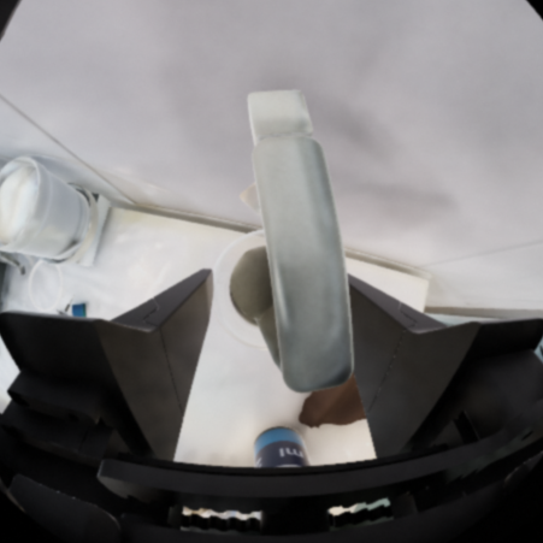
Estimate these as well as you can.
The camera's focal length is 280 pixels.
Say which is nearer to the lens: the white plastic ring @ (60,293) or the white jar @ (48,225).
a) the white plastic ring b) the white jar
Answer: b) the white jar
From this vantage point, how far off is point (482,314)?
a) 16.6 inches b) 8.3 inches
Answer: a) 16.6 inches
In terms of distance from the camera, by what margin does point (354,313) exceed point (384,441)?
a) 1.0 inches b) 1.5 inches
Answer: a) 1.0 inches
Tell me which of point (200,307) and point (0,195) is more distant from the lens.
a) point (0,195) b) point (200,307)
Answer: a) point (0,195)
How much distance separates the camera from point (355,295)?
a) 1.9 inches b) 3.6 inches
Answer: b) 3.6 inches
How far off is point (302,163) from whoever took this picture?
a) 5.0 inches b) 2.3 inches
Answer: b) 2.3 inches
